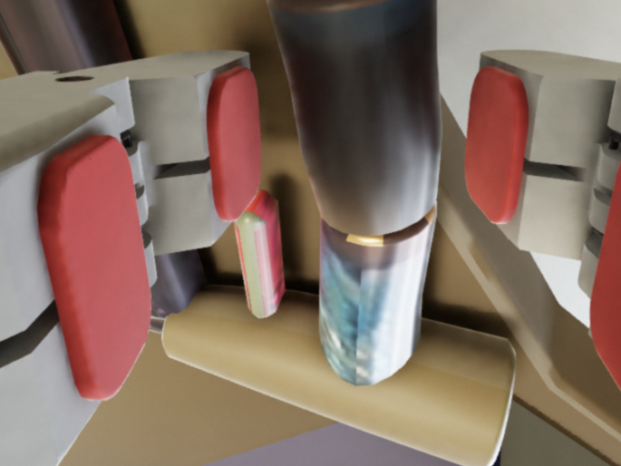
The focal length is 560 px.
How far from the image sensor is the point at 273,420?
1.081 ft

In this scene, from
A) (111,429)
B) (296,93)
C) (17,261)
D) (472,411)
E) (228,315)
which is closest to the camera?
(17,261)

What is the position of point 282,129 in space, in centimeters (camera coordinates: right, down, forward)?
(-0.9, -3.3, 17.9)

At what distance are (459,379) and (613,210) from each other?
125 mm

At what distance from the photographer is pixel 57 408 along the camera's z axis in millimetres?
62

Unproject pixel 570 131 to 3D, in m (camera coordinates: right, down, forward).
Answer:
(0.047, -0.018, 0.099)

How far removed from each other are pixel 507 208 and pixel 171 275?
0.133 metres

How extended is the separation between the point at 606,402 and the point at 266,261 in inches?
6.85

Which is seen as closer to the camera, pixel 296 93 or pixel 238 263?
pixel 296 93

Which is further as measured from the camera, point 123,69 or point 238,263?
point 238,263

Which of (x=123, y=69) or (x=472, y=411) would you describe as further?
(x=472, y=411)

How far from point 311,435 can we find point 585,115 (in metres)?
0.268

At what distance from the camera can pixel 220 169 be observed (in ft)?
0.368

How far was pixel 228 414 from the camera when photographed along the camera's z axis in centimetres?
34.0

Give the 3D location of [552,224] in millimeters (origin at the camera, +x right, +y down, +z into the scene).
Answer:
(47, -2, 107)

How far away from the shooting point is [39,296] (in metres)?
0.059

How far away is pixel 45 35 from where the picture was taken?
147 millimetres

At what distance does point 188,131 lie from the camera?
0.106m

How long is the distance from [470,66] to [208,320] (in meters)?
0.953

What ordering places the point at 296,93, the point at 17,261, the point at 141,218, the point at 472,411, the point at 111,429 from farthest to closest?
the point at 111,429
the point at 472,411
the point at 296,93
the point at 141,218
the point at 17,261

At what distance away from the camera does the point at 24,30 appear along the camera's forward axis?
0.148m

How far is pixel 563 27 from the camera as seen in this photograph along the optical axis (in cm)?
94.4

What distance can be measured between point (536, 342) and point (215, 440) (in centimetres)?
23.4
